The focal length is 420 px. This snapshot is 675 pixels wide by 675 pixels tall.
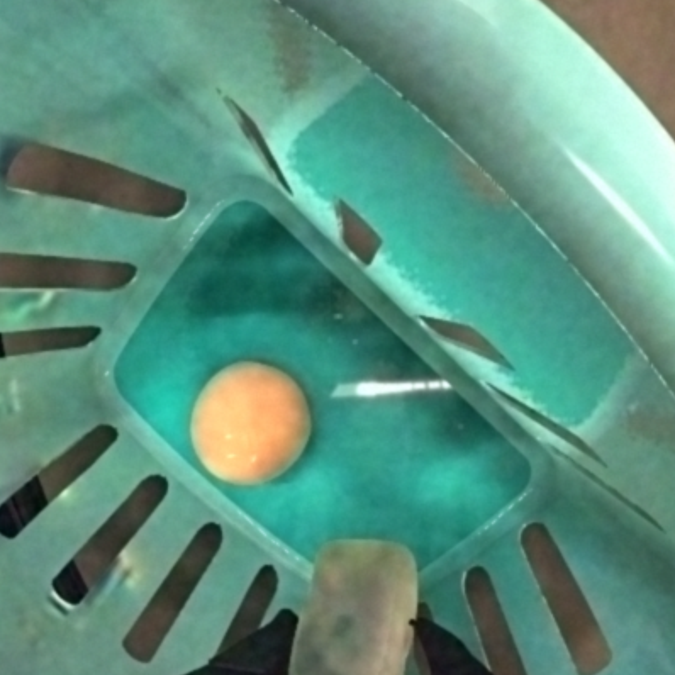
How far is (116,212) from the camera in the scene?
11.5 cm

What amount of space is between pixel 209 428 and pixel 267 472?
2.4cm

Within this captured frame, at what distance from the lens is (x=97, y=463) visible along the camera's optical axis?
0.148 meters

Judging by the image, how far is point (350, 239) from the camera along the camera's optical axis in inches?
5.70

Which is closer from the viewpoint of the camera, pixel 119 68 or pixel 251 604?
pixel 119 68

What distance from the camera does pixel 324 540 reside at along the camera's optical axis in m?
0.171

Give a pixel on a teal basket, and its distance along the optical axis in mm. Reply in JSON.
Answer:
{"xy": [92, 16], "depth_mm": 49}

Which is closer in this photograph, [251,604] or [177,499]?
[177,499]

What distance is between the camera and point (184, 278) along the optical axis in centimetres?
15.5

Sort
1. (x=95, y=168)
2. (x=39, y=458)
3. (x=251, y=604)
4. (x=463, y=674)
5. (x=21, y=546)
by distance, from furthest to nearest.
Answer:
1. (x=251, y=604)
2. (x=95, y=168)
3. (x=39, y=458)
4. (x=21, y=546)
5. (x=463, y=674)

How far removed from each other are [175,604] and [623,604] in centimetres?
22.4

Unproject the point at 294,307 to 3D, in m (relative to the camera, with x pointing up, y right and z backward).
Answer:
(0.011, -0.016, -0.151)

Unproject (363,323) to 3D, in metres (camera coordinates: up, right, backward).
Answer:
(0.005, 0.009, -0.148)

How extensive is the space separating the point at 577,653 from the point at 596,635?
1.9 centimetres

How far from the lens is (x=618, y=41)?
11.1 cm

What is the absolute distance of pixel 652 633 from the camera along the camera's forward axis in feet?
0.243

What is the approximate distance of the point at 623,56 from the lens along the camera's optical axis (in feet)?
0.369

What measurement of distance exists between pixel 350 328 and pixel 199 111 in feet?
0.289
